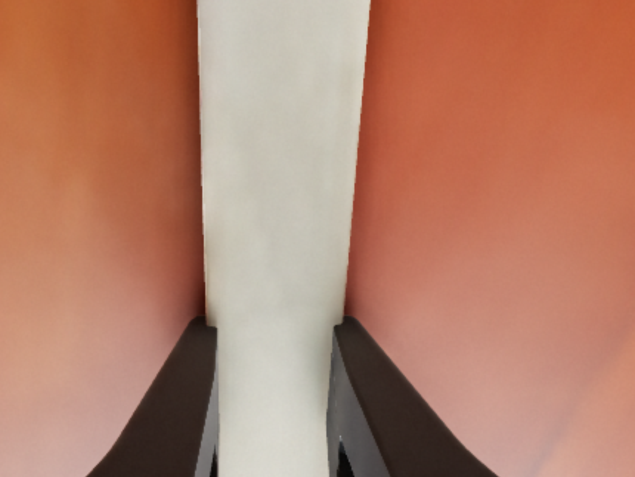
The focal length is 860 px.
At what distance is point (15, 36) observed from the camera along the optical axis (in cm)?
8.2

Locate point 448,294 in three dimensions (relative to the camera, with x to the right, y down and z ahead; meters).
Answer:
(0.016, 0.007, 0.106)

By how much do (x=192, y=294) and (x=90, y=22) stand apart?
36 mm

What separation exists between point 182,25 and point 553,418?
7.4 centimetres

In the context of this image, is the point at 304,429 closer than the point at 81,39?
No

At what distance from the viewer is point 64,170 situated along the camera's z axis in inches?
3.60

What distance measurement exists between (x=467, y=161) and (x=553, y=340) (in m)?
0.030

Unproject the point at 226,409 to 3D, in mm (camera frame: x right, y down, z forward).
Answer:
(-11, 21, 109)

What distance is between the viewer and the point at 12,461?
120mm

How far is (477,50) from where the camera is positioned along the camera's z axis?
0.087 m

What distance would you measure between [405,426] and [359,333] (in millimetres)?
22

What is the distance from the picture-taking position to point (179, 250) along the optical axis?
0.099 m

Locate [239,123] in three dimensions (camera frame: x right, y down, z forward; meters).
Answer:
(-0.008, -0.011, 0.084)

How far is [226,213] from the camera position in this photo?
0.298 feet

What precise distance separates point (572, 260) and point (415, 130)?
0.027 m

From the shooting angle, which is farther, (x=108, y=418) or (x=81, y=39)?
(x=108, y=418)

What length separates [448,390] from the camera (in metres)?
0.117

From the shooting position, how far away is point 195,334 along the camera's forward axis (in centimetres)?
9.8

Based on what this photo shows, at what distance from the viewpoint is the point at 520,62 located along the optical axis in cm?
8.8

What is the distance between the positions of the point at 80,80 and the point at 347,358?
4.0 cm
